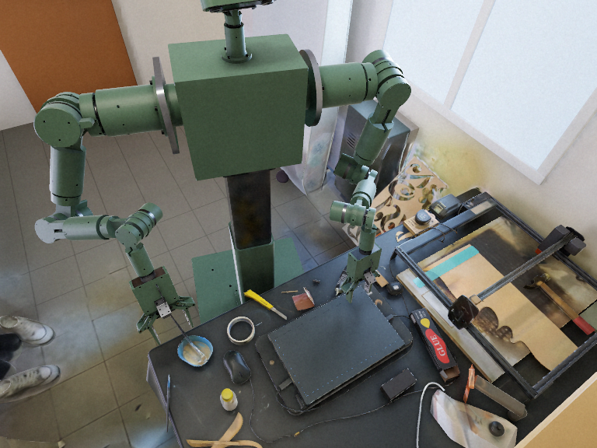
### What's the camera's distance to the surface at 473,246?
4.9 ft.

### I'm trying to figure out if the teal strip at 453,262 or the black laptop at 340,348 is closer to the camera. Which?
The black laptop, I think.

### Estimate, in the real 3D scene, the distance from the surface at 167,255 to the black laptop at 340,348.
Close to 4.9 ft.

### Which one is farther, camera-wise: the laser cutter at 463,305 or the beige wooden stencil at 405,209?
My answer is the beige wooden stencil.

